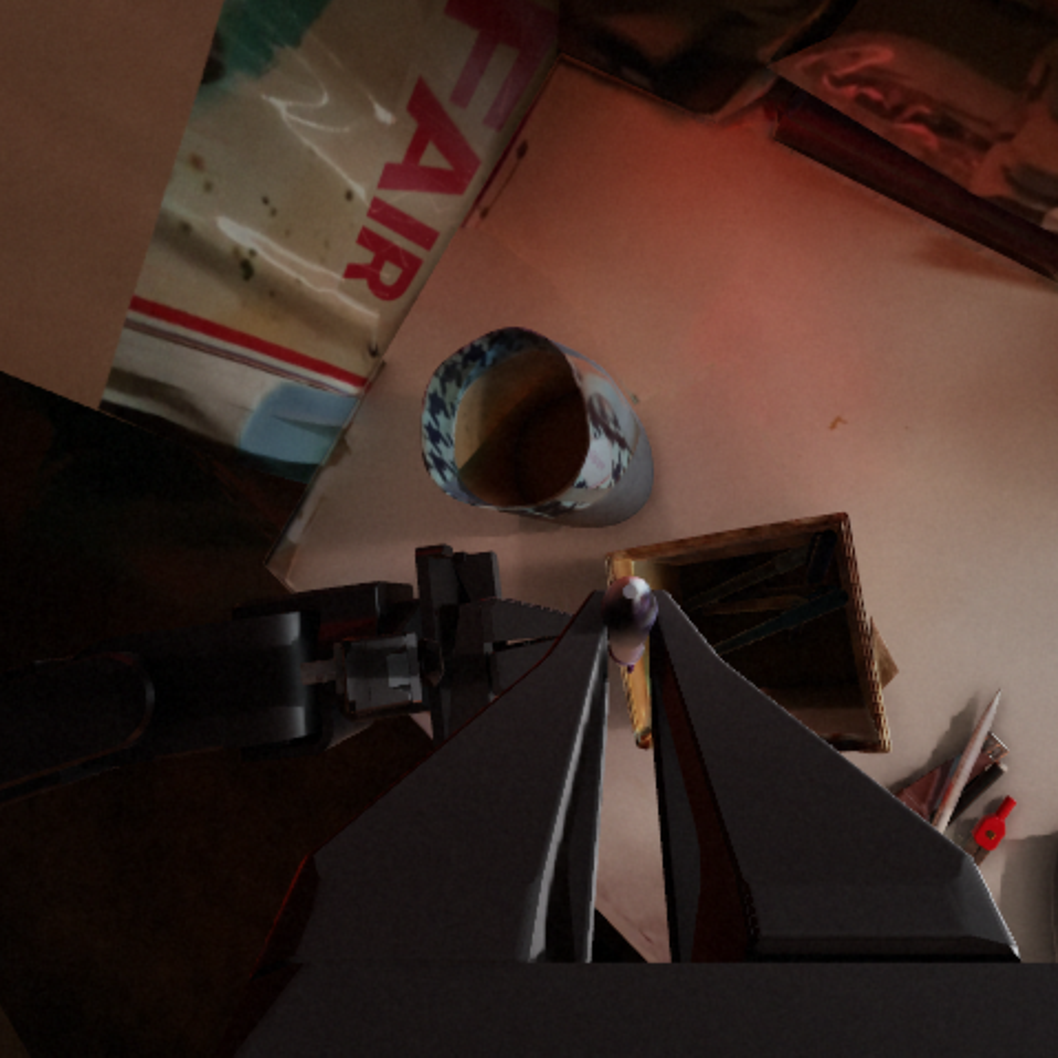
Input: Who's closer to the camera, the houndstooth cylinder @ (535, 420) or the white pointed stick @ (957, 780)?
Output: white pointed stick
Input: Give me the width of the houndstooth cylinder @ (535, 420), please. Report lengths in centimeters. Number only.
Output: 11.1
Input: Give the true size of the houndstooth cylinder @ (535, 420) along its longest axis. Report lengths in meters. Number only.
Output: 0.169
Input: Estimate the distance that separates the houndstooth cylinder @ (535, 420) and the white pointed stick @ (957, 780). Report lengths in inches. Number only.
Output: 16.1
